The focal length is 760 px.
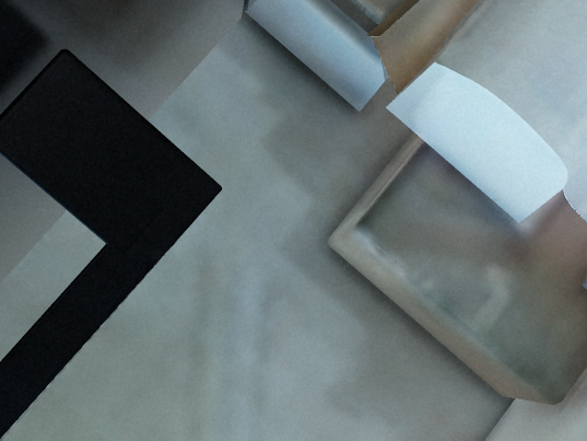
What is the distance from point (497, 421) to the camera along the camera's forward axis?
1.566ft

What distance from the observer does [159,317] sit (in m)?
0.458

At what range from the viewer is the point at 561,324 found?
1.324ft

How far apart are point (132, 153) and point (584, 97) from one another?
0.250 meters

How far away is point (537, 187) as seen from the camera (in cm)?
36.2

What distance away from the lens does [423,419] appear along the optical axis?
18.54 inches

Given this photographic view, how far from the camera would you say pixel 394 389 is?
18.55 inches

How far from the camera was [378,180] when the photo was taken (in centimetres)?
46.4

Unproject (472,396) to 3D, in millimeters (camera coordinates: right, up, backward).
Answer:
(114, -112, -477)

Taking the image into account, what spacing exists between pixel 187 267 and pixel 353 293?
0.105 meters

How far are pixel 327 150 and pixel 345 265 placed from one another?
0.074 meters

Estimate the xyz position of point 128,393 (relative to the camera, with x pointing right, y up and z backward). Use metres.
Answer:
(-0.098, -0.103, -0.449)

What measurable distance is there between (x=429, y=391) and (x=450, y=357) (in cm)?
2.6

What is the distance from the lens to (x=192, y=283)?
0.464 metres

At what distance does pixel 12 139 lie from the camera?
0.133 metres

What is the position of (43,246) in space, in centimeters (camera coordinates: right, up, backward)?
(-14.9, -1.6, -45.5)
